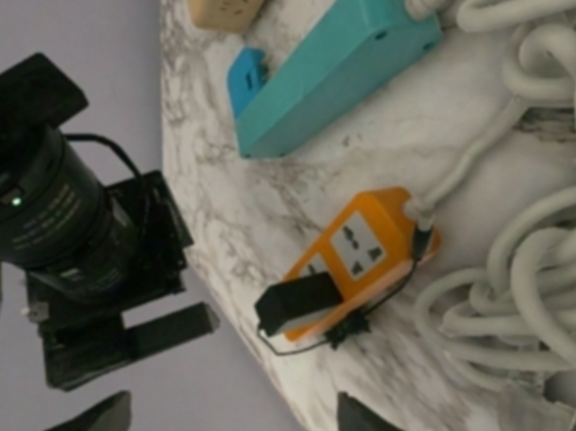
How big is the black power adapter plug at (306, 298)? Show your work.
Actual span ≈ 5.8 cm
Opposite edges: (258, 315), (337, 288)
Span in pixels = √((337 − 258)² + (315 − 288)²) = 83 px
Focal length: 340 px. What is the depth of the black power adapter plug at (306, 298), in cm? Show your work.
Distance from the camera = focal length × actual span ÷ span in pixels = 340 × 5.8 ÷ 83 = 23.8 cm
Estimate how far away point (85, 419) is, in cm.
10.5
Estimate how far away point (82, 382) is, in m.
0.206
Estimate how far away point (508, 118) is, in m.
0.148
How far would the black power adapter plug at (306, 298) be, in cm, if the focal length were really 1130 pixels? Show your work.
Distance from the camera = focal length × actual span ÷ span in pixels = 1130 × 5.8 ÷ 83 = 79.0 cm
